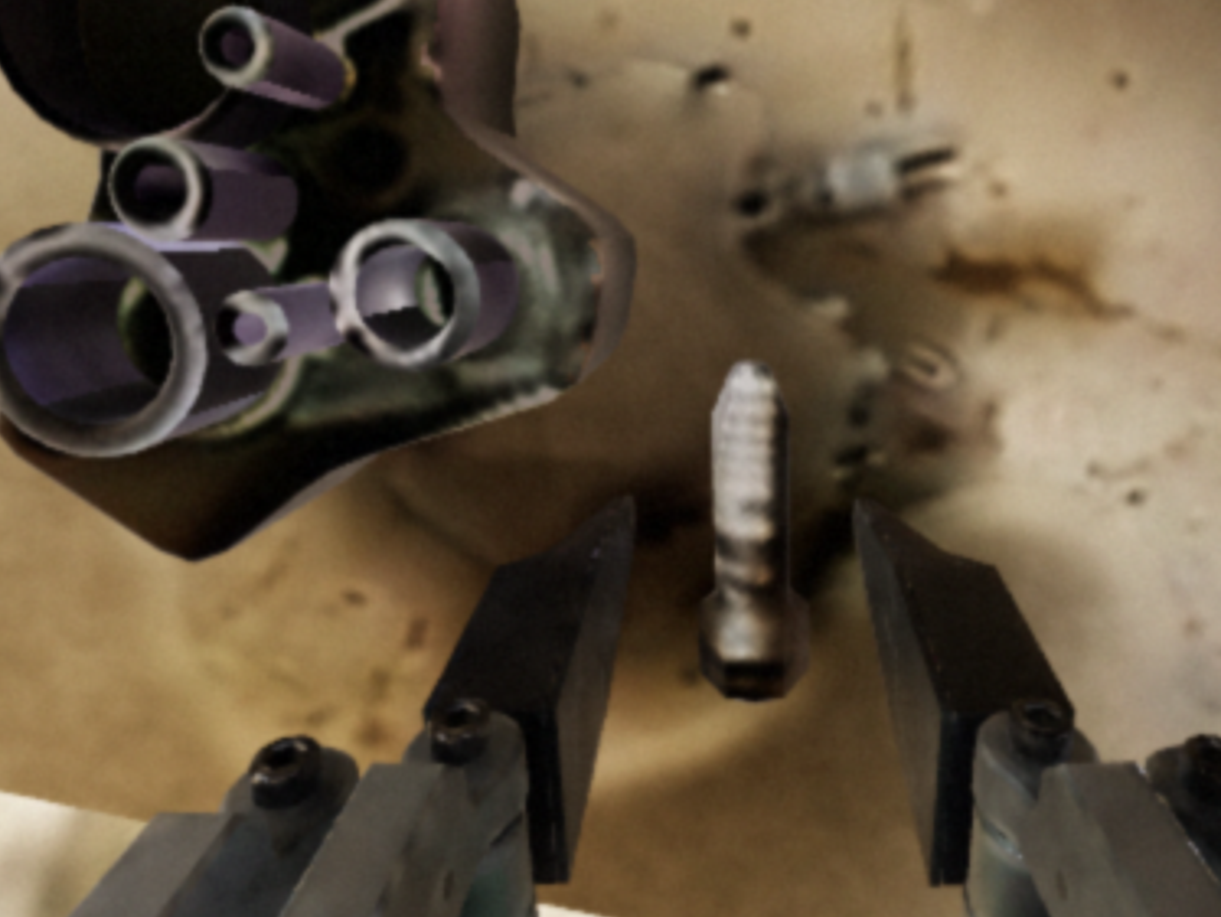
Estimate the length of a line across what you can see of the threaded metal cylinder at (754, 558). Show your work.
Actual span: about 5.4 cm
Edges: (754, 358), (754, 701)
Span in pixels = 701 - 358 = 343 px
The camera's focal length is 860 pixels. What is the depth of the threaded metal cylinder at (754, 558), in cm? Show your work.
Distance = focal length * actual span / span in pixels = 860 * 5.4 / 343 = 13.5 cm
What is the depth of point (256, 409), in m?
0.122
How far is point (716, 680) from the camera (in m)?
0.137
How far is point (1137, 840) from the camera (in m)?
0.055
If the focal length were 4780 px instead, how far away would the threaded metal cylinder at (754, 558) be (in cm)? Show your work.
Distance = focal length * actual span / span in pixels = 4780 * 5.4 / 343 = 75.3 cm
